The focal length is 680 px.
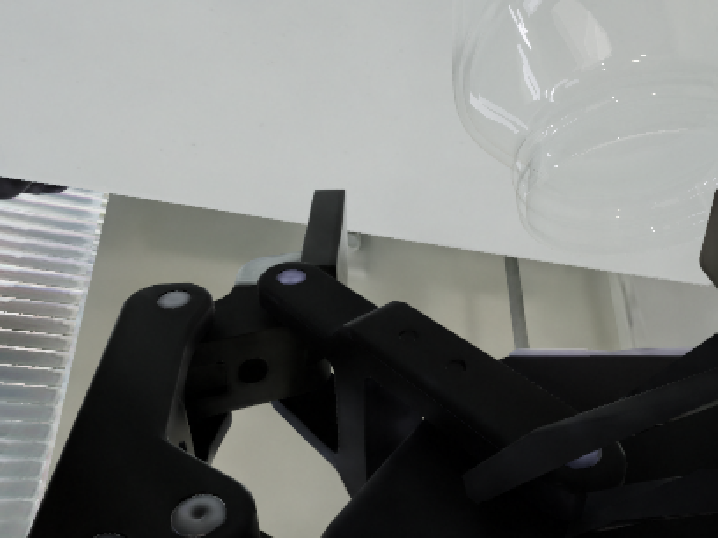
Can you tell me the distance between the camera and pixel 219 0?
323 mm

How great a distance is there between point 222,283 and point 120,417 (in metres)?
0.830

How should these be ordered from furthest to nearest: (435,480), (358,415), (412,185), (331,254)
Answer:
(412,185) > (331,254) > (358,415) > (435,480)

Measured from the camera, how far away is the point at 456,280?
3.326 ft

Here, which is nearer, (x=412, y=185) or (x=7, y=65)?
(x=7, y=65)

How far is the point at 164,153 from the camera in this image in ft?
1.438

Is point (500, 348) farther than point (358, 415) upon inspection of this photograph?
Yes

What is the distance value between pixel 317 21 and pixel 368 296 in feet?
2.123

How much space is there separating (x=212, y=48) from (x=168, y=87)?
0.043 meters

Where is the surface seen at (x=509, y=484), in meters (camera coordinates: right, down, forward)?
(0.016, 0.022, 0.070)

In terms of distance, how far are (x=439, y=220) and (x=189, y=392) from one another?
0.411m

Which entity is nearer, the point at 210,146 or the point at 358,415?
the point at 358,415

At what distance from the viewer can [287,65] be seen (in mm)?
362

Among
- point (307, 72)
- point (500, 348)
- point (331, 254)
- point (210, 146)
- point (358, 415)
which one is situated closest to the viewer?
point (358, 415)

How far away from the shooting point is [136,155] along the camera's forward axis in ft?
1.445

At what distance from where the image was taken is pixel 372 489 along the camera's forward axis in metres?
0.079

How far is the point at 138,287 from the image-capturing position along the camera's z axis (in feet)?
2.850

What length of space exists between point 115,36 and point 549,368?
320 millimetres

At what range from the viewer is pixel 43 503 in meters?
0.076

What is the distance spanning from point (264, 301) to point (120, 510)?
44 millimetres

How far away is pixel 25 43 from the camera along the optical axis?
0.351 meters

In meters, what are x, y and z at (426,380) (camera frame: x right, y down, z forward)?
(0.008, 0.014, 0.084)

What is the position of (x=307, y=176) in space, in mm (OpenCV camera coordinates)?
(-35, -63, 460)
